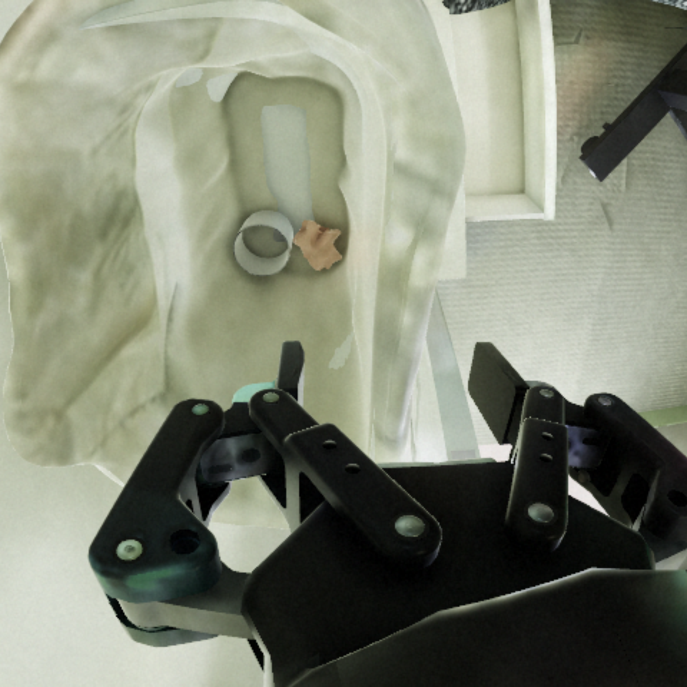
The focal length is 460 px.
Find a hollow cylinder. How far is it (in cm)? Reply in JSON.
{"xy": [275, 219], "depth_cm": 41.6}
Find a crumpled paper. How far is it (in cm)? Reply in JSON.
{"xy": [307, 238], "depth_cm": 40.7}
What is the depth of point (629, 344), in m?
1.242
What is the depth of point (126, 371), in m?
0.250
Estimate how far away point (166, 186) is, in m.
0.278
